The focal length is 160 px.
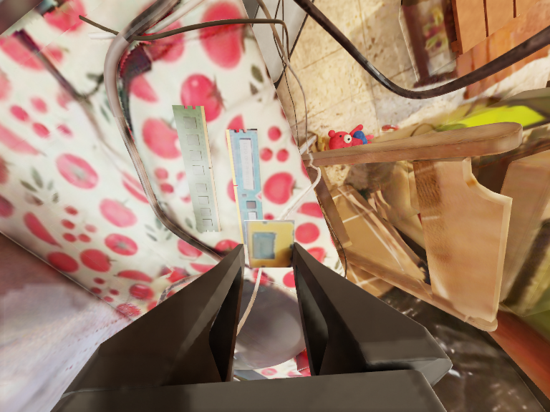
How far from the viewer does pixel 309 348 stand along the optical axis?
7.6cm

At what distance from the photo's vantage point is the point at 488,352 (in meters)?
0.396

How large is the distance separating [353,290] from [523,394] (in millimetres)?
680

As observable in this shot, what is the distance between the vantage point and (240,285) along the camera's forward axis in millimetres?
96

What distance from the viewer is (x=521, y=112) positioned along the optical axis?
662mm

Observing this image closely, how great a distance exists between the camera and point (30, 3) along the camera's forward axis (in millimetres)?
112

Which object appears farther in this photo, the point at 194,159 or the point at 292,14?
the point at 292,14

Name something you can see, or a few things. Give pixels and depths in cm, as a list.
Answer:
- blue ram stick (245, 141): 15.6 cm
- light wooden chair (470, 290): 29.6 cm
- gold processor chip (267, 252): 10.7 cm
- dark cable (112, 53): 12.2 cm
- green ram stick (198, 176): 16.9 cm

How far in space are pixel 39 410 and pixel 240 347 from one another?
218 millimetres

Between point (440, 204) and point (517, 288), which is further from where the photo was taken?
point (517, 288)

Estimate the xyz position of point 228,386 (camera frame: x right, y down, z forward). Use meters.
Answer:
(-0.009, 0.033, 0.030)

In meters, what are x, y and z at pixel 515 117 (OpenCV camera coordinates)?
(0.950, -0.349, 0.650)

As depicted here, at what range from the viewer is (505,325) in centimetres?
45.3

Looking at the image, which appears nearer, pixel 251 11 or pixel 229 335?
pixel 229 335

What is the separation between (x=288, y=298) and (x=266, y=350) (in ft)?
0.429

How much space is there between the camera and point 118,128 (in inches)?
5.65

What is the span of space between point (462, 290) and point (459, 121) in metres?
0.962

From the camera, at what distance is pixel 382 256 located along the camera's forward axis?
637 millimetres
